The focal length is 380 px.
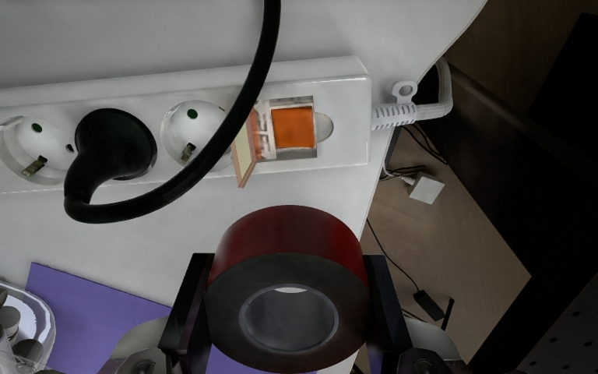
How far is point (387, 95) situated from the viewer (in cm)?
22.0

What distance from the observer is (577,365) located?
0.304 meters

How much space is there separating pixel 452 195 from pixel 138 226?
1048 millimetres

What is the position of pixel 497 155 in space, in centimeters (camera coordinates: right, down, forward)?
(24.6, -3.9, 46.5)

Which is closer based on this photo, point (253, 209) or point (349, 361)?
point (253, 209)

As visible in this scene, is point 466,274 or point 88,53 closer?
point 88,53

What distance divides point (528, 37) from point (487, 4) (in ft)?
0.455

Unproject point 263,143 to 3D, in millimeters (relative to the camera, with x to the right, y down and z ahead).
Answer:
(-18, -22, 190)

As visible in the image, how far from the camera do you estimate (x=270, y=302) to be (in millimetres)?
132

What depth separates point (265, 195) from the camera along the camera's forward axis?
254mm

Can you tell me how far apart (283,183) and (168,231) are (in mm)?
91

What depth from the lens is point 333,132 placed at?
0.603ft

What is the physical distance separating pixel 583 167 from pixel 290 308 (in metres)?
0.374

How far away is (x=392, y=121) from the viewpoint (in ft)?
0.660

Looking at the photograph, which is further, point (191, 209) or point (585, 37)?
point (585, 37)

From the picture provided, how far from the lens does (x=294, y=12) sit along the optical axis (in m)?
0.196

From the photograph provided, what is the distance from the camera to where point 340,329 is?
113mm
